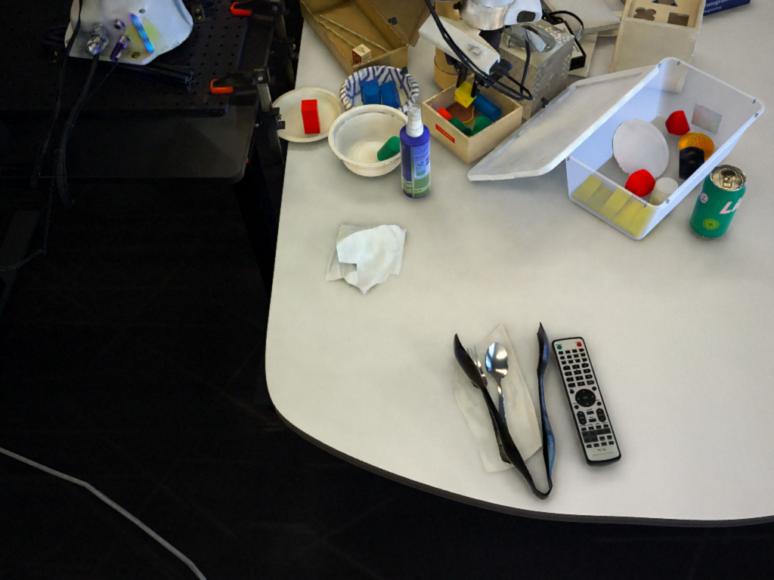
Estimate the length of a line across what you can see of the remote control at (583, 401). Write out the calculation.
Physical span ≈ 5.1 cm
Opposite edges: (569, 406), (602, 396)
Span in the image = sqrt((602 - 569)^2 + (406 - 396)^2) = 34 px
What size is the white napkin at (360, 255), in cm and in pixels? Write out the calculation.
Physical span ≈ 12.2 cm
Opposite edges: (331, 250), (401, 263)
Span in the image = sqrt((401 - 331)^2 + (263 - 250)^2) = 71 px
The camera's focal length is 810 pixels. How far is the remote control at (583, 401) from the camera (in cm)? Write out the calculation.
Depth = focal length * physical span / span in the image = 810 * 5.1 / 34 = 121.5 cm
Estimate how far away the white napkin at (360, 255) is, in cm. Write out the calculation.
Depth = focal length * physical span / span in the image = 810 * 12.2 / 71 = 139.2 cm
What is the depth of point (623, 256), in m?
1.34
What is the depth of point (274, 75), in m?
2.79
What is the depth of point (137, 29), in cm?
135.2
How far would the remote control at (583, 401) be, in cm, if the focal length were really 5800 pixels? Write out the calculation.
Depth = focal length * physical span / span in the image = 5800 * 5.1 / 34 = 870.0 cm
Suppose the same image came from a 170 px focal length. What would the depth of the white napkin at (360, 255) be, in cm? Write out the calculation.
Depth = focal length * physical span / span in the image = 170 * 12.2 / 71 = 29.2 cm
